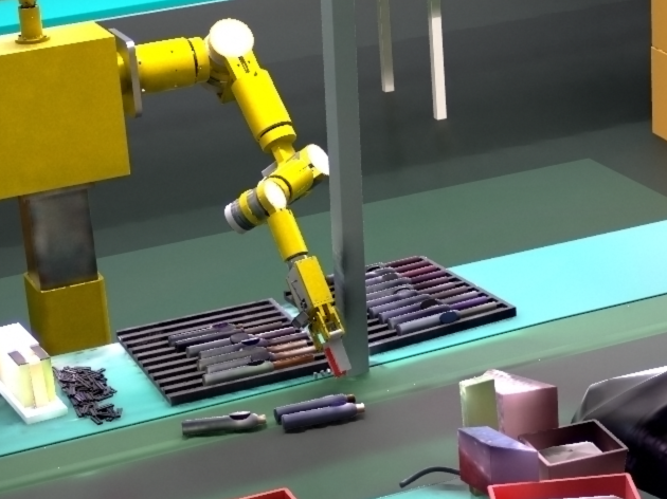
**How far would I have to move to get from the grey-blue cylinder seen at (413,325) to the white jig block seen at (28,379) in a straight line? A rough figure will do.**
Roughly 0.7 m in a straight line.

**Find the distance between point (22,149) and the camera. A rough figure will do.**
About 4.0 m.

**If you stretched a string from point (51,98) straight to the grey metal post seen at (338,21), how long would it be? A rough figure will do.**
About 0.7 m, straight-line.

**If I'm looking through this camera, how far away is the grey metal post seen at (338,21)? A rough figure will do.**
The grey metal post seen at (338,21) sits about 3.5 m away.

